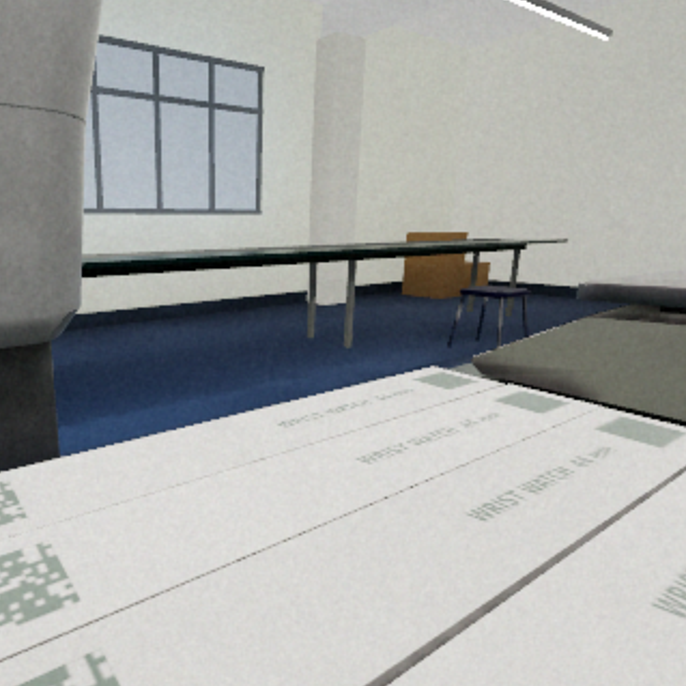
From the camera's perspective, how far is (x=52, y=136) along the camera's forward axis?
0.252 m

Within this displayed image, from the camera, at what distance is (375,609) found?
0.066 metres

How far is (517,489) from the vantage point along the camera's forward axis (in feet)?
0.340

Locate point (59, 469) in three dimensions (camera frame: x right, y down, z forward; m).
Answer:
(-0.057, 0.025, 0.085)

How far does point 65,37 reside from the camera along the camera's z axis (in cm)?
24.6

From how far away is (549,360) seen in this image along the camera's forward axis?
496mm

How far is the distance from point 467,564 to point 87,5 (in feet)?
1.092

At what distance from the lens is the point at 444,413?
0.139m

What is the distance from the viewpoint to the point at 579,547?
9.1 centimetres

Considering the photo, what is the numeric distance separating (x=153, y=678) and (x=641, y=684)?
0.166 feet

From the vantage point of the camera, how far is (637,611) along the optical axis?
7.5 cm

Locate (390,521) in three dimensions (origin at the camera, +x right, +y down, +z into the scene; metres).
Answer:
(0.004, 0.029, 0.086)

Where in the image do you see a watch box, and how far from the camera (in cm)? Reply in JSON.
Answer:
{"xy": [22, 588], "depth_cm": 5.5}
